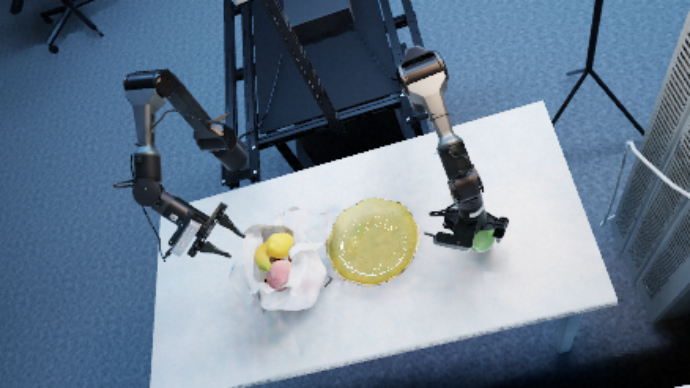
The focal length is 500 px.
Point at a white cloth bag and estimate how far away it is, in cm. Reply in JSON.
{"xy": [306, 287], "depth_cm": 122.0}
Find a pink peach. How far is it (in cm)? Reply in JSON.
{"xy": [276, 281], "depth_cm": 117.2}
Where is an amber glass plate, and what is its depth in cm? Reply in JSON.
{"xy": [377, 245], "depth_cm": 131.4}
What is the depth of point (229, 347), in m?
1.301
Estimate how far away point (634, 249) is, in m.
1.695
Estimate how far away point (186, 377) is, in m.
1.296
